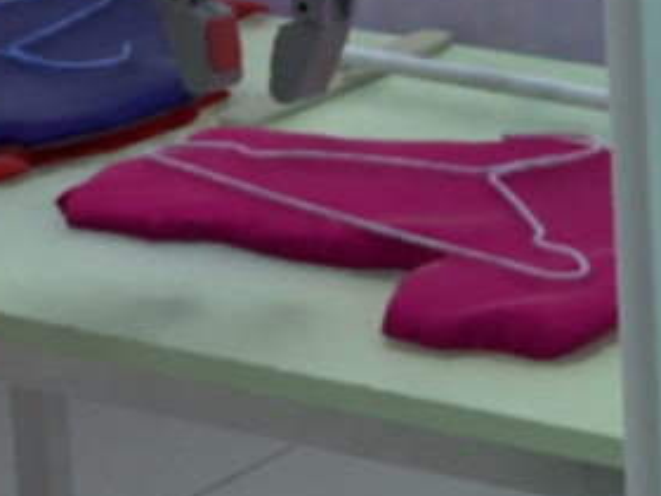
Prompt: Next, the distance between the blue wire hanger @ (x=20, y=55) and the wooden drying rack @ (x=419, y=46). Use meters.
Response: 0.26m.

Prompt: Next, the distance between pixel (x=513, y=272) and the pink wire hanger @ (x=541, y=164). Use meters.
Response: 0.21m.

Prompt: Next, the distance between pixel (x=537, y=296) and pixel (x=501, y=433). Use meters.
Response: 0.14m.

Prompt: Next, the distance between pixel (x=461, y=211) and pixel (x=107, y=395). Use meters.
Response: 0.23m.

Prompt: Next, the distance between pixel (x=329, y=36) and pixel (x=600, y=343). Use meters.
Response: 0.24m.

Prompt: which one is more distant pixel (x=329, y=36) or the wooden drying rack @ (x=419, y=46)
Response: The wooden drying rack @ (x=419, y=46).

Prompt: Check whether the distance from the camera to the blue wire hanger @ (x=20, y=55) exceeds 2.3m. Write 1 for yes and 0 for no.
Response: 1

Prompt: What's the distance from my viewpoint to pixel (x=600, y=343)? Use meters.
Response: 3.47m.

